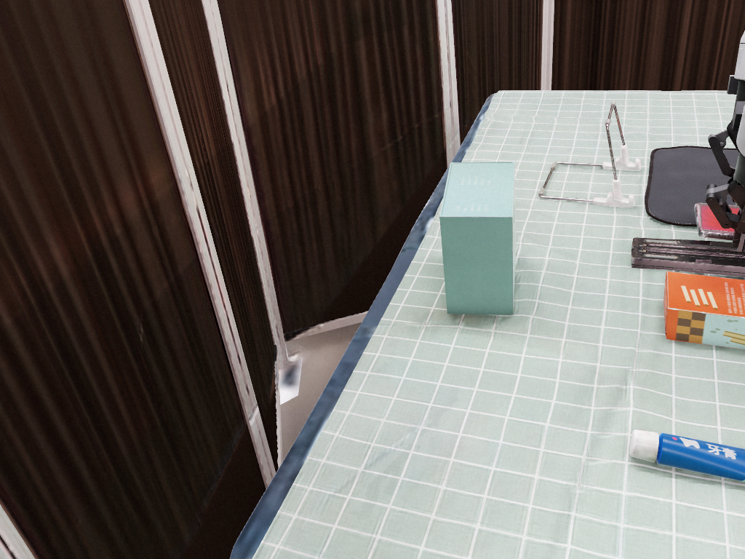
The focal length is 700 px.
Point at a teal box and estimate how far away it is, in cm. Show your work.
Pixel: (485, 265)
Edges: (477, 162), (477, 314)
Apparent span = 314 - 162 = 152 px
True span ~ 22.3 cm
Distance = focal length * true span / apparent span = 700 * 22.3 / 152 = 102.7 cm
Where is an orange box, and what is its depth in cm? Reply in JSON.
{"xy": [701, 317], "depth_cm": 87.6}
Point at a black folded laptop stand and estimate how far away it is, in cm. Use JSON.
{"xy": [708, 261], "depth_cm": 101.5}
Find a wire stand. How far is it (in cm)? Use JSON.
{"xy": [616, 199], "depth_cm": 119.1}
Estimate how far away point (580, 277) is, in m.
1.040
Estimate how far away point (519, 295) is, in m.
1.018
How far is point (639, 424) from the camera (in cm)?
78.9
